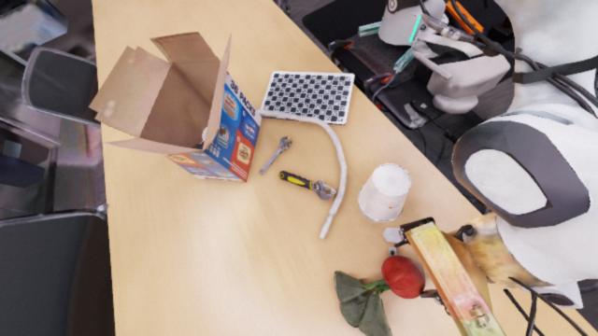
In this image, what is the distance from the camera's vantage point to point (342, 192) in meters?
0.545

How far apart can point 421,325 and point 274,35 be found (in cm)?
107.2

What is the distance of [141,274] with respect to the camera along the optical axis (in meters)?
0.567

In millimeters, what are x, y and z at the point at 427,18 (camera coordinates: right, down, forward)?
(166, -194, 269)

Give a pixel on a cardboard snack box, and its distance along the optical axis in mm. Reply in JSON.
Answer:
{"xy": [135, 93], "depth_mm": 475}

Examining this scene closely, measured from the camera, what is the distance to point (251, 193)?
1.997 feet

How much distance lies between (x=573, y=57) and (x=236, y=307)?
0.683 meters

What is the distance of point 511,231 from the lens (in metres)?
0.225

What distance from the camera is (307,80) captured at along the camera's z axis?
0.731m

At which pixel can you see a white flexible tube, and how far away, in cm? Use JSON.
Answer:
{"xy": [335, 140], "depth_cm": 61.2}

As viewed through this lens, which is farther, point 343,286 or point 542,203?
point 343,286

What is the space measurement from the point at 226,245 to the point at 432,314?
49.4 centimetres

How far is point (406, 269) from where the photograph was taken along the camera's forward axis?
40.5cm

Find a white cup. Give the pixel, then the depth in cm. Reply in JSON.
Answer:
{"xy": [391, 182], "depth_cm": 34.7}

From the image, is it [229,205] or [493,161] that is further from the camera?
[229,205]

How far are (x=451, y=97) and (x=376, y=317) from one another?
0.597 metres

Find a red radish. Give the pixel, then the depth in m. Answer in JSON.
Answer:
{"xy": [399, 281], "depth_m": 0.401}

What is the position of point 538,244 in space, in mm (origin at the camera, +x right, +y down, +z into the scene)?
(235, 75, 205)

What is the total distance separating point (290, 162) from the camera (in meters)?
0.628

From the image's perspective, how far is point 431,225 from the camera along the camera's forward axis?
0.272 metres

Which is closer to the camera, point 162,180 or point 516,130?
point 516,130
